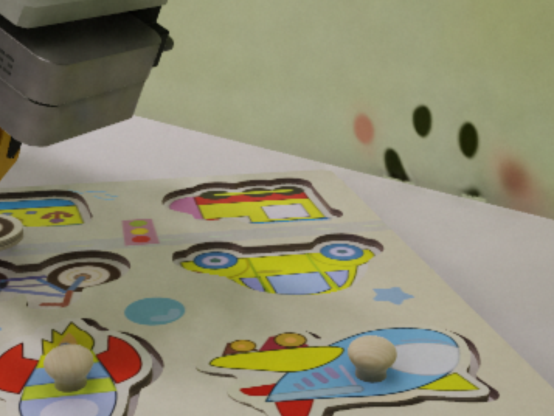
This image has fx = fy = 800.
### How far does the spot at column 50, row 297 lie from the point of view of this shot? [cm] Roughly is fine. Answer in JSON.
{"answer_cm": 26}

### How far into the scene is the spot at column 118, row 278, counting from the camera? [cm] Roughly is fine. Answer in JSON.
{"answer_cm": 27}

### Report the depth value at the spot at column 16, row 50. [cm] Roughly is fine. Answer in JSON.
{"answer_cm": 17}

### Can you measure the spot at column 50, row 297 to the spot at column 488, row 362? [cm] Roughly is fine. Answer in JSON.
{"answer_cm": 14}

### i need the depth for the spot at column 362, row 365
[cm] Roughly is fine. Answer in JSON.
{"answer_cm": 21}

